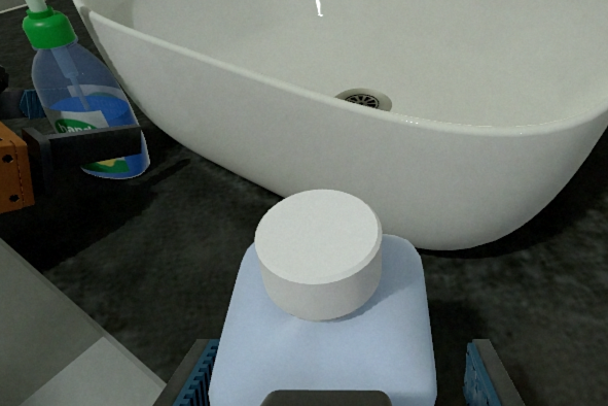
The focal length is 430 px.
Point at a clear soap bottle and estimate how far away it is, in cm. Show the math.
Pixel: (62, 73)
Edge pixels: (41, 105), (112, 73)
Size in pixels = sqrt((112 - 41)**2 + (105 - 73)**2) = 78 px
Actual size ~ 6.1 cm
Depth = focal length * actual size / size in pixels = 430 * 6.1 / 78 = 33.6 cm
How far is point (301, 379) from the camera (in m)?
0.113
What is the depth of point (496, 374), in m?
0.138
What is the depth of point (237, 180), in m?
0.380
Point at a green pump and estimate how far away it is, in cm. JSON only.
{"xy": [43, 22], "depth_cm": 29.6}
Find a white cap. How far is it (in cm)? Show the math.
Pixel: (336, 244)
Edge pixels: (318, 189), (318, 320)
Size in pixels = 320 - 189 = 131 px
Actual size ~ 3.6 cm
Depth = focal length * actual size / size in pixels = 430 * 3.6 / 131 = 11.8 cm
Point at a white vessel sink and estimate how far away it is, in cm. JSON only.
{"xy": [415, 98], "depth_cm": 44.9}
